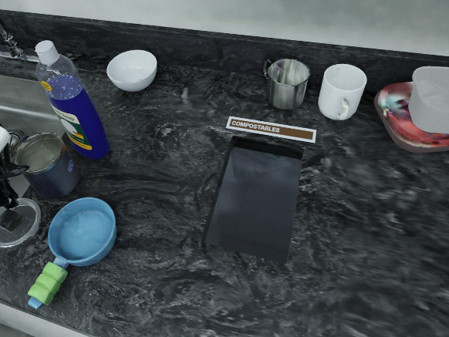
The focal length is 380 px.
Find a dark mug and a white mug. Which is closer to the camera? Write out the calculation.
Dark mug: pixel (44, 175), depth ≈ 66.0 cm
White mug: pixel (343, 85), depth ≈ 79.1 cm
Comparison: 66.0 < 79.1
Answer: dark mug
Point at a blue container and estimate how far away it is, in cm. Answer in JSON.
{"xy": [82, 232], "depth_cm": 66.7}
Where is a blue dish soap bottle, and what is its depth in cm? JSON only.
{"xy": [69, 106], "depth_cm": 65.2}
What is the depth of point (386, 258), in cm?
58.6
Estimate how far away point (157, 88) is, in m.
0.897
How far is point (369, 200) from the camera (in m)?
0.652
